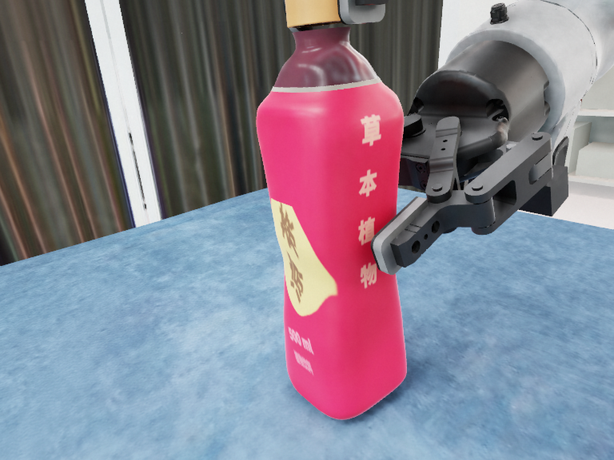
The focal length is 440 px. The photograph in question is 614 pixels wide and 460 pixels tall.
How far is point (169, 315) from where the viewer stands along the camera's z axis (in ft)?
1.195

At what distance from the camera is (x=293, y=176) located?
199 mm

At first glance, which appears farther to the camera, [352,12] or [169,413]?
[169,413]

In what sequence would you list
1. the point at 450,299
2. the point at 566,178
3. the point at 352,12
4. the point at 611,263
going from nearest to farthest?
the point at 352,12 < the point at 566,178 < the point at 450,299 < the point at 611,263

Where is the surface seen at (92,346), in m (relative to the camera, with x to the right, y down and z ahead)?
(-0.160, 0.087, 0.329)

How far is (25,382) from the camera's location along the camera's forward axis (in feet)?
0.970

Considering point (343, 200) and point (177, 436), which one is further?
point (177, 436)

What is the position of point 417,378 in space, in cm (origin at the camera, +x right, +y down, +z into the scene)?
(6.9, 9.2, 27.4)

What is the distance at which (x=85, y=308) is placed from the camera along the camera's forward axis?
0.384m

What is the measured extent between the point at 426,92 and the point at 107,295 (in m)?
0.323

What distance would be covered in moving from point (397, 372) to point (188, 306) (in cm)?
19.7

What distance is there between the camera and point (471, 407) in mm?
248

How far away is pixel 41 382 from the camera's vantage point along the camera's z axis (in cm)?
29.4

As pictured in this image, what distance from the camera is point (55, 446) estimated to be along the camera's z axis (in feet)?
0.796

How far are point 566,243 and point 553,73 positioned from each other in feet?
0.759

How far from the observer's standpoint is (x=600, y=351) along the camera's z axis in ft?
0.937

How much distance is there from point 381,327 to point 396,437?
0.192 ft

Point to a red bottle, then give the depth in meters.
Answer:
(322, 115), 0.180 meters
